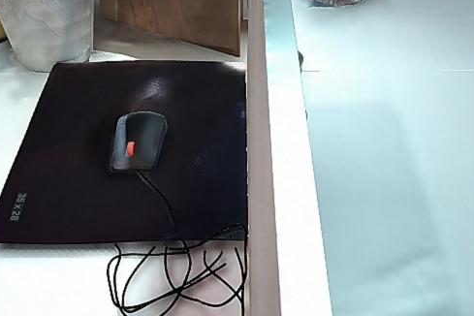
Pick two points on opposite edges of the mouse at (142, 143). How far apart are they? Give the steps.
Real size ≈ 5.8 cm
Opposite edges: (115, 139), (161, 146)
Apparent size = √((161 - 115)² + (146 - 139)²) = 47 px
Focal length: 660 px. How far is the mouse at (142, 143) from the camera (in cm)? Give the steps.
Distance = focal length × real size / apparent size = 660 × 5.8 / 47 = 81.4 cm
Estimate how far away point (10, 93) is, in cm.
97.7
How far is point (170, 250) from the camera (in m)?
0.735
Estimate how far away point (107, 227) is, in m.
0.735
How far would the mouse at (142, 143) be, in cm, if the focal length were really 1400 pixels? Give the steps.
Distance = focal length × real size / apparent size = 1400 × 5.8 / 47 = 172.8 cm
